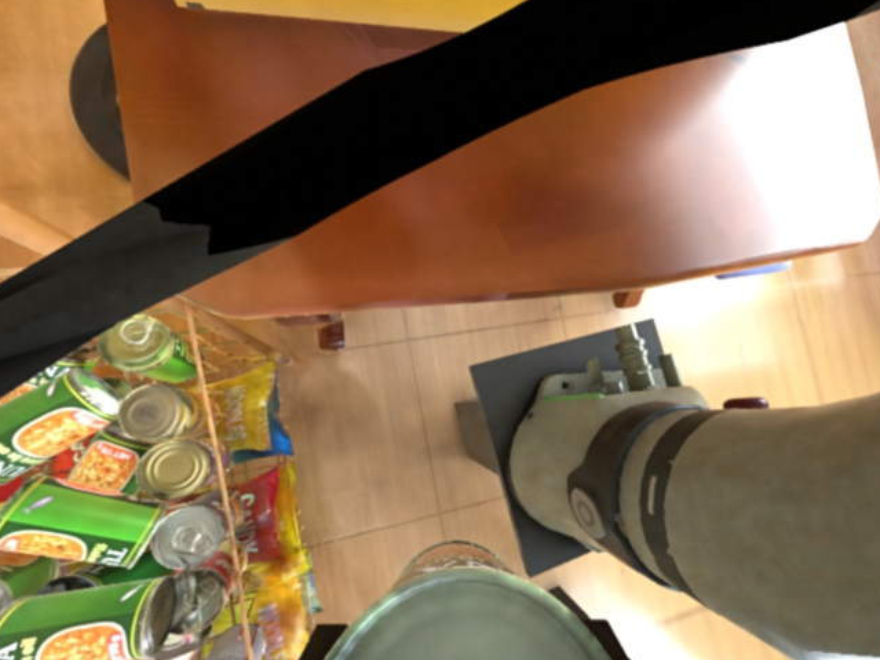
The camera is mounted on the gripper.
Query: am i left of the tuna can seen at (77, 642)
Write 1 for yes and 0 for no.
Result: 0
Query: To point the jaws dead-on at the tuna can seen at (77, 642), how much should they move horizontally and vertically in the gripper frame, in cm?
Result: Left 26.1 cm, down 12.6 cm.
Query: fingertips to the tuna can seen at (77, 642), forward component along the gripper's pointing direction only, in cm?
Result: About 13.8 cm.
